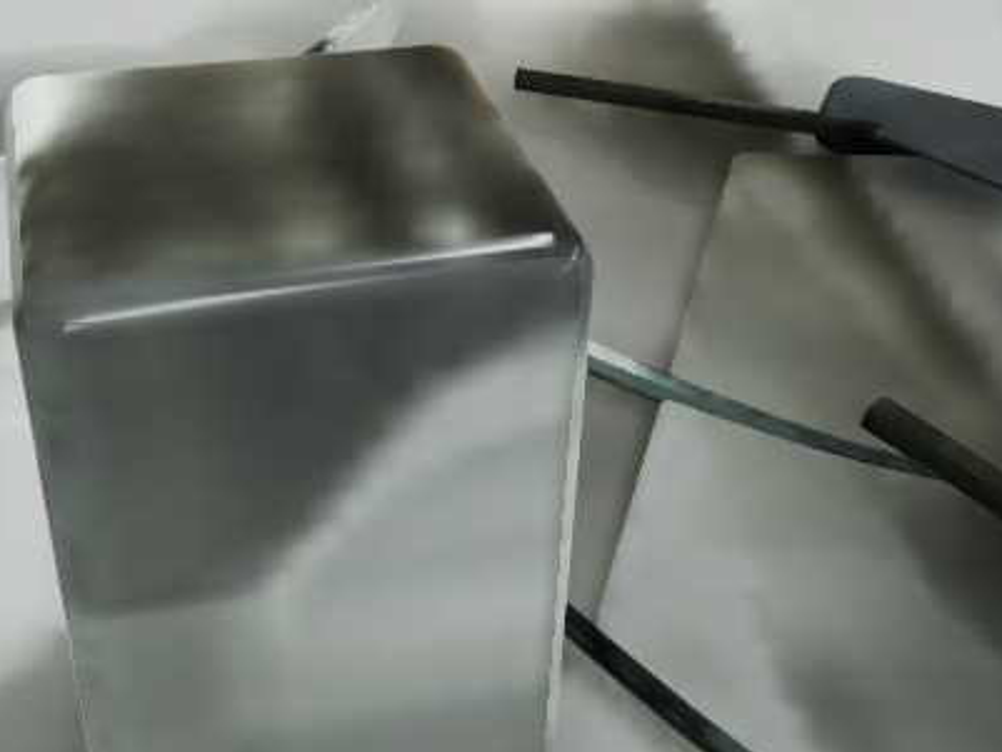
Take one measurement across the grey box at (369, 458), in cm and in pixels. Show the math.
True span: about 5.8 cm
Opposite edges: (40, 486), (579, 441)
Span in pixels = sqrt((579 - 40)^2 + (486 - 441)^2) = 541 px
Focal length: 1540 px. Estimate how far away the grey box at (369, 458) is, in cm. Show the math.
Depth = focal length * true span / span in pixels = 1540 * 5.8 / 541 = 16.5 cm
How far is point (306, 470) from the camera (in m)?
0.164
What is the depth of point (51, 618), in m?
0.240
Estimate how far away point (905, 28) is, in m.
0.440
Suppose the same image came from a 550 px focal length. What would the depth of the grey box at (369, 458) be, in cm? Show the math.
Depth = focal length * true span / span in pixels = 550 * 5.8 / 541 = 5.9 cm
